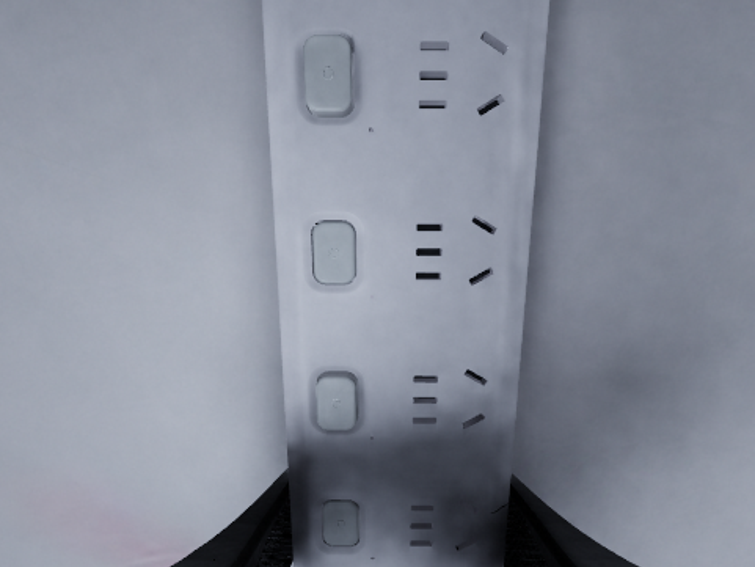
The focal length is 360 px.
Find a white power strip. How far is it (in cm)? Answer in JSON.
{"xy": [434, 170], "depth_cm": 9.1}
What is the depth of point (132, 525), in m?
0.147
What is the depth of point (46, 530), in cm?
14.8
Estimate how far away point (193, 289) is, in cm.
12.7
